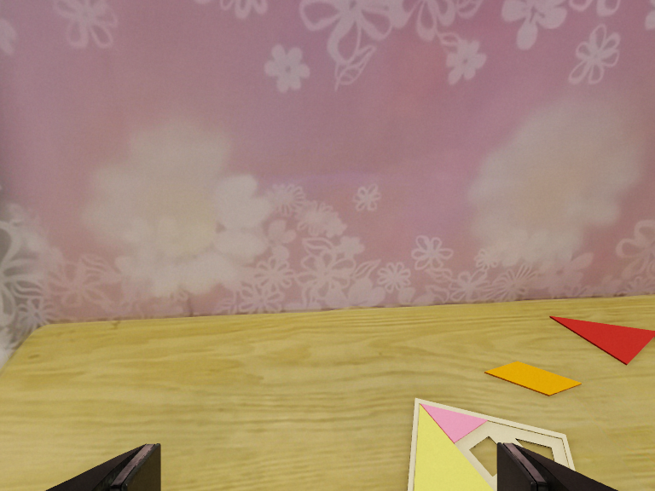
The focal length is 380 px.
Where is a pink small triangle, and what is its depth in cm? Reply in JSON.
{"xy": [466, 424], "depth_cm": 33.9}
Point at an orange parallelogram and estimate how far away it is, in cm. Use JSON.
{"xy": [533, 380], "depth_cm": 38.3}
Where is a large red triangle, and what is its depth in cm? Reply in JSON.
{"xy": [630, 340], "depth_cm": 43.2}
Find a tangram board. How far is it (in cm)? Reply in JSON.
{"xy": [514, 431], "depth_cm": 33.7}
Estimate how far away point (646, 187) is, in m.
0.416
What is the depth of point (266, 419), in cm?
34.1
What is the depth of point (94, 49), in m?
0.276
